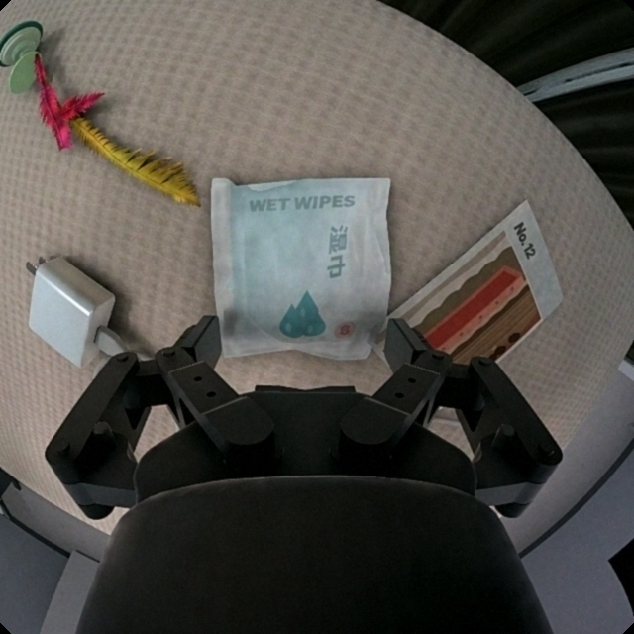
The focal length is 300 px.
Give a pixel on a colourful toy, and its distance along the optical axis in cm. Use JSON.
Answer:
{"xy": [49, 108], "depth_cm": 9.7}

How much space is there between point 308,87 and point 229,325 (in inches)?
5.30

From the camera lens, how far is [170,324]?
6.68 inches

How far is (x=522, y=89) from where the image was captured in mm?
444

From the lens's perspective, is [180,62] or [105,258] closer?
[180,62]

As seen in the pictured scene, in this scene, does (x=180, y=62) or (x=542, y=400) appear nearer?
(x=180, y=62)

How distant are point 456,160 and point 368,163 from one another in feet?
0.169

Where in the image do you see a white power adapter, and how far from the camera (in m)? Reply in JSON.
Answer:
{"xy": [72, 319], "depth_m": 0.136}

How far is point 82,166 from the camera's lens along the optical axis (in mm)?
129

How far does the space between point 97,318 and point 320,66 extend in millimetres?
186

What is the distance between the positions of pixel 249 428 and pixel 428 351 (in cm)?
7.8

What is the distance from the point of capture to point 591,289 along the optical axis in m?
0.174

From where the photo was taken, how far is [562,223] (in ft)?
0.507

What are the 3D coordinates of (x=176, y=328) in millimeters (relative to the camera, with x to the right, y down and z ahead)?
(-85, 7, 171)

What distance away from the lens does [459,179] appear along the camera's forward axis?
0.145 meters

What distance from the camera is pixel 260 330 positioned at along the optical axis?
6.33 inches

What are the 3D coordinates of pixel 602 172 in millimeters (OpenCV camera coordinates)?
(574, -290, 365)

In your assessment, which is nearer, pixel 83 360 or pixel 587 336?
pixel 83 360

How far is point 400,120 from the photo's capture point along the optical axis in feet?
0.436

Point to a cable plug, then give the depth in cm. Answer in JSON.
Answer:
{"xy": [112, 345], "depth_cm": 15.4}
